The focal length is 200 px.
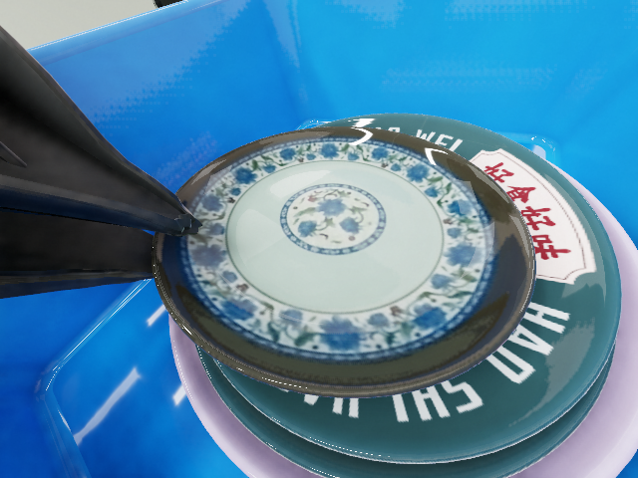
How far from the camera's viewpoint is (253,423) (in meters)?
0.07

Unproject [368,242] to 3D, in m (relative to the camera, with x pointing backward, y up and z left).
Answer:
(-0.091, -0.002, -0.022)

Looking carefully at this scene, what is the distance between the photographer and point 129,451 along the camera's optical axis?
9.8 centimetres

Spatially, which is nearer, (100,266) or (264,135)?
(100,266)

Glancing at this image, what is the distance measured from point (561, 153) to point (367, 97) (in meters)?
0.17

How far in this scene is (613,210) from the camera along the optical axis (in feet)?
0.31

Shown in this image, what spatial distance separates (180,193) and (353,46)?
8.29 inches

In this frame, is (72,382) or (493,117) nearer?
(72,382)

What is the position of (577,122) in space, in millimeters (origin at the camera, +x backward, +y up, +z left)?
(-144, 83, -185)

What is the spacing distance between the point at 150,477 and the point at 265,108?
276 millimetres

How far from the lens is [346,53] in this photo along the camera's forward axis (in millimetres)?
197

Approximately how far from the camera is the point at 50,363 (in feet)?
0.42

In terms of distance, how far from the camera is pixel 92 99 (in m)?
0.12

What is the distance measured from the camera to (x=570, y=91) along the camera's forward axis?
5.64 inches

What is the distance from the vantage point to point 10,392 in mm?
114

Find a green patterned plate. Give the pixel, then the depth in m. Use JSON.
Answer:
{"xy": [264, 296], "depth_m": 0.074}

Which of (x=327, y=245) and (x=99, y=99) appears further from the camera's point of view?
(x=99, y=99)

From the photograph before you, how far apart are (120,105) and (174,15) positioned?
75mm
